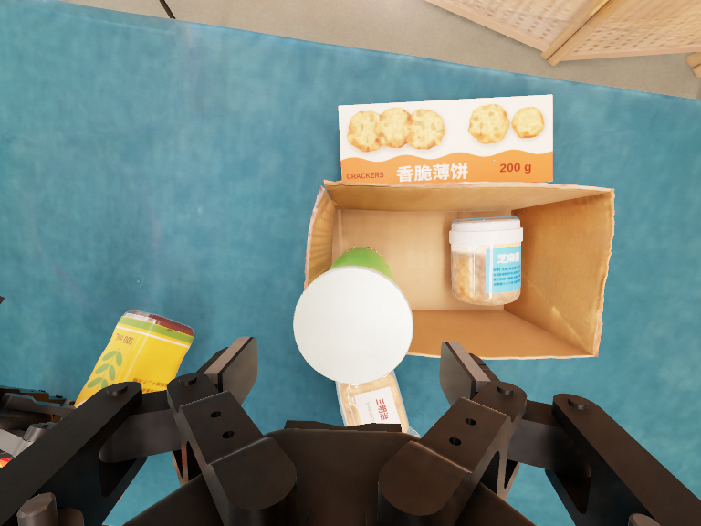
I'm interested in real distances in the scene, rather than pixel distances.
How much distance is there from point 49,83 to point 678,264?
0.813 meters

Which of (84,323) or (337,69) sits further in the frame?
(84,323)

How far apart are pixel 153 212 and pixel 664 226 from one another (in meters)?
0.638

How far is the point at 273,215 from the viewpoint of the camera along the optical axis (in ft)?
1.296

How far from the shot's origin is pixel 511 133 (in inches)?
12.84

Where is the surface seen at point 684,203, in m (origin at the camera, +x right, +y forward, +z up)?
(0.401, 0.372, 0.072)

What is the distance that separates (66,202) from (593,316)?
604 mm

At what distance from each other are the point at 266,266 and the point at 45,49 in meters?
0.380

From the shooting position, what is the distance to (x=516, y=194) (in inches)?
10.71

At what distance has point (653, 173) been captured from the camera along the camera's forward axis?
0.370m

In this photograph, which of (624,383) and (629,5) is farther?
(629,5)

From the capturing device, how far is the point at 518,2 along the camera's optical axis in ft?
2.892

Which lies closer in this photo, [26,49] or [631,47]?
[26,49]

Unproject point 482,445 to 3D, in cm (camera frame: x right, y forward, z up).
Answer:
(2.8, 6.7, -3.9)

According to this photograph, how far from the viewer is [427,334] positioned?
1.012ft

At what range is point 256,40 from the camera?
0.372 m

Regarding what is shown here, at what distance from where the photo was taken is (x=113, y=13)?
0.376 m
